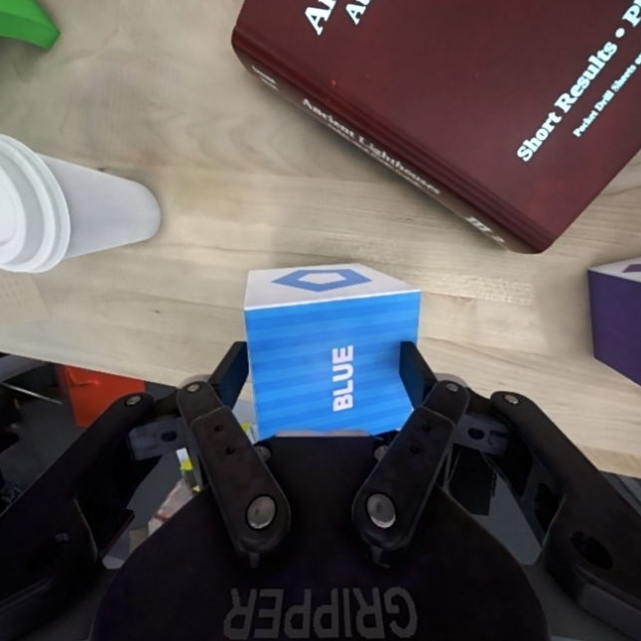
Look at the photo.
The gripper must shift which way to line up with the white paper cup located at (133, 218), left or right?
Left.
The green arch located at (10, 10) - right of the hand or not?
Nope.
Operator question: how far should I jog the arm left/right and up/down to center on the surface at (579, 380)? A rough figure will do.
Right: 22 cm, then down: 6 cm.
How far away from the viewer does the white paper cup located at (133, 218) sit? A rough figure will do.
20 cm.
Find the gripper displacement, left-right and up-down in the camera view, that aligns it with the surface at (285, 144). A rough figure will do.
Left: 3 cm, then up: 13 cm.
